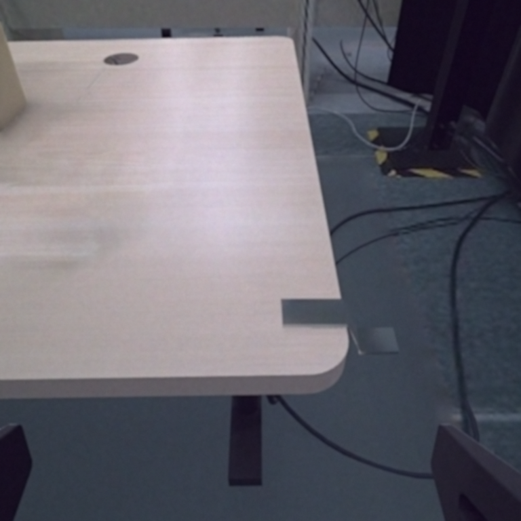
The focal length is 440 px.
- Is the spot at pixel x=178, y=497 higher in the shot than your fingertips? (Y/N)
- N.
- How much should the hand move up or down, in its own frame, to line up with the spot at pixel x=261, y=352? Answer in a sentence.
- Move 7.2 cm down.
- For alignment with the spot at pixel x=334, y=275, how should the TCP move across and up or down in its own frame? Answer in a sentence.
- Shift 5.9 cm right and 5.0 cm down.
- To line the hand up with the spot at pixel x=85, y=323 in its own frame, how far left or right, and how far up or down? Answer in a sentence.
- You'd move 10.4 cm left and 6.6 cm down.
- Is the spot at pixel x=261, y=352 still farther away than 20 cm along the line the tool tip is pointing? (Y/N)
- N
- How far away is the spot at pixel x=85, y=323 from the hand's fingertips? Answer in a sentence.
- It measures 20.1 cm.
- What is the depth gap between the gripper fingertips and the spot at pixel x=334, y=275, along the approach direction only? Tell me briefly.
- About 19.6 cm along the axis.
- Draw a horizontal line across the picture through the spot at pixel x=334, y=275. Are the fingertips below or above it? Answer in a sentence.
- The fingertips appear below the spot at pixel x=334, y=275 in the picture.
